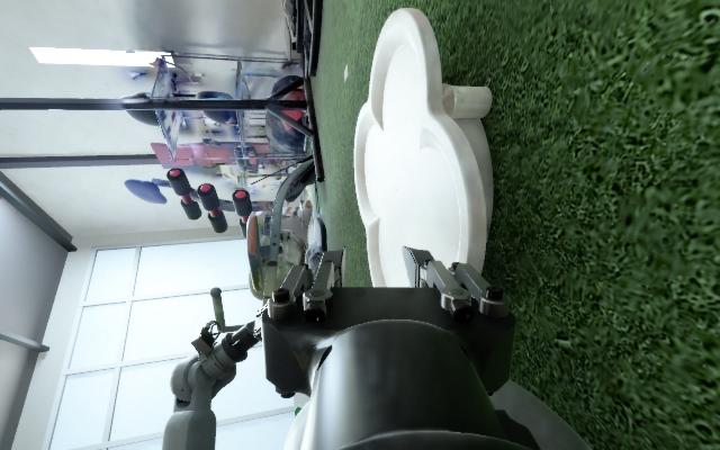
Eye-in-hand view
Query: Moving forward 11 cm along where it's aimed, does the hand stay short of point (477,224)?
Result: no
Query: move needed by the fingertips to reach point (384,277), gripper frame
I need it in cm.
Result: The fingertips need to go 3.8 cm right, 17.6 cm down and 37.8 cm forward.
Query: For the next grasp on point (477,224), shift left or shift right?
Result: Confirmed: right.
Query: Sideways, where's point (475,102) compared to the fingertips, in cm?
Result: 12.2 cm right to line up with point (475,102).
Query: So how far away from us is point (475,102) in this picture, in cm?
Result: Its depth is about 38.1 cm.
